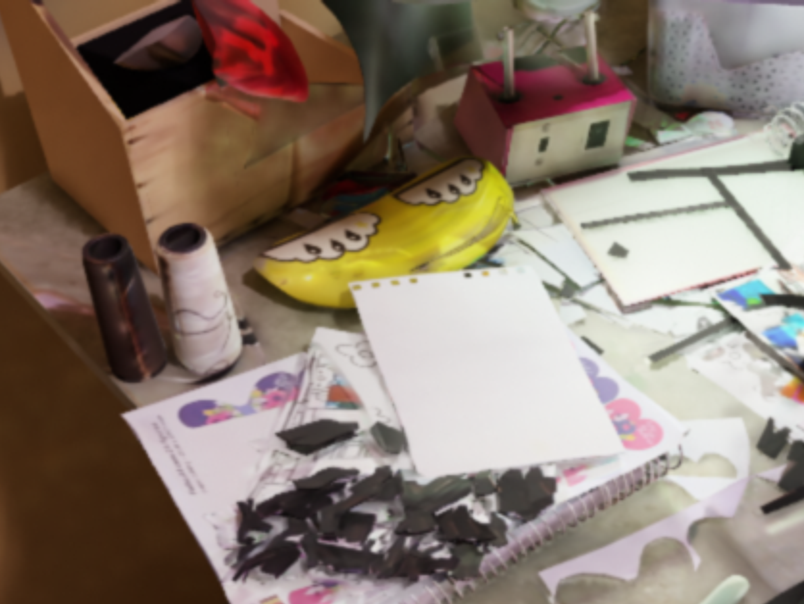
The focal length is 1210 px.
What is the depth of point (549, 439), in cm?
76.9
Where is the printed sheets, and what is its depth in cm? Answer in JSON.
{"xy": [202, 462], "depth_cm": 80.1}
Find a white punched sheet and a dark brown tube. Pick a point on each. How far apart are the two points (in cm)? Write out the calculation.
White punched sheet: pixel (497, 368), depth ≈ 82.6 cm
Dark brown tube: pixel (110, 254), depth ≈ 86.0 cm
Difference across the image ≈ 28.2 cm
Depth difference = 86.0 - 82.6 = 3.4 cm
Straight-line distance = √(difference across the image² + depth difference²) = √(28.2² + 3.4²) = 28.4 cm
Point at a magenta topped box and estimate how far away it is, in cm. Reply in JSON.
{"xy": [560, 102], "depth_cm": 98.4}
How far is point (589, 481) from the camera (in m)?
0.75
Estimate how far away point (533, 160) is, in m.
1.00
